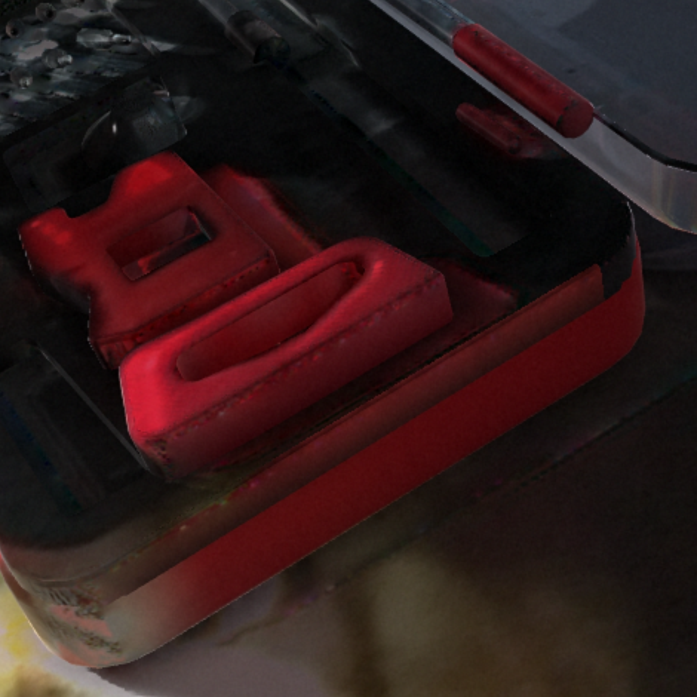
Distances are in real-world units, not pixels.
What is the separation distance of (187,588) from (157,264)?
0.053 meters

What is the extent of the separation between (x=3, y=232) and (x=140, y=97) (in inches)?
1.40

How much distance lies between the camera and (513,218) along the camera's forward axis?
215mm

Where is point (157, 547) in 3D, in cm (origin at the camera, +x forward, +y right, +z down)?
(18.5, -2.5, 2.6)

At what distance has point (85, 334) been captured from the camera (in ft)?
0.702

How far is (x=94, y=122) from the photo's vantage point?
0.258m

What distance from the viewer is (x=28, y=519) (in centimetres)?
19.1

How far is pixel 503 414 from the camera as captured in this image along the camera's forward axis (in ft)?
0.677

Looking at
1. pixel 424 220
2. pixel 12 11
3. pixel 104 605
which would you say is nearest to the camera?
pixel 104 605

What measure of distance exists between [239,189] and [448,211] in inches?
1.39

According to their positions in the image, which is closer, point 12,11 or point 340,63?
point 340,63

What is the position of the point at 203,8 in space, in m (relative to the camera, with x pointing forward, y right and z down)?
(0.271, -0.028, -0.067)

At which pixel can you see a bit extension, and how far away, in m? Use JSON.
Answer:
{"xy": [246, 31], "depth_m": 0.255}

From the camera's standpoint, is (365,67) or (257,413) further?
(365,67)

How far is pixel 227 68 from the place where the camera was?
0.834 ft

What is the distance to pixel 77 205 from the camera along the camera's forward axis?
236mm

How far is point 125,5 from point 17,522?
12.8 cm

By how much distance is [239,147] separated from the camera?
237 mm
